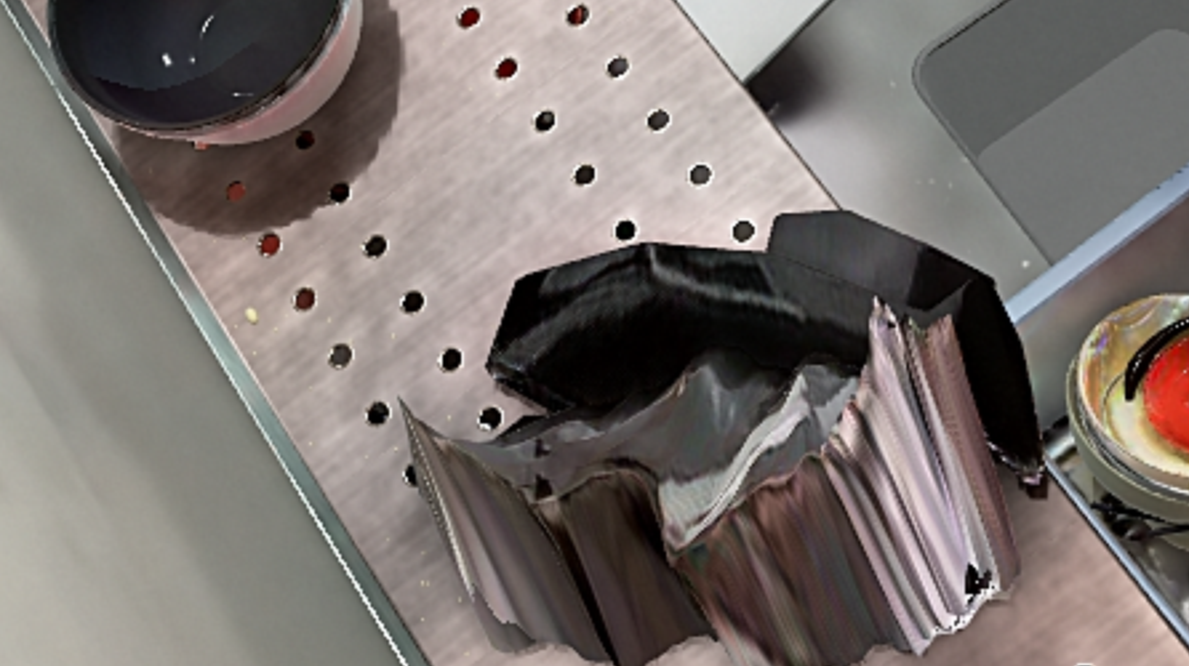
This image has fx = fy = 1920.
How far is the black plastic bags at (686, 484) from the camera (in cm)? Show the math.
True span: about 26.8 cm
Edge pixels: (442, 538), (1036, 408)
Span in the image = sqrt((1036 - 442)^2 + (538 - 408)^2) = 608 px
Distance = focal length * true span / span in the image = 1920 * 26.8 / 608 = 84.6 cm
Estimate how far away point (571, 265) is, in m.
0.891
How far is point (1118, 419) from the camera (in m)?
1.380
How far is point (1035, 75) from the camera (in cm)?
187.5
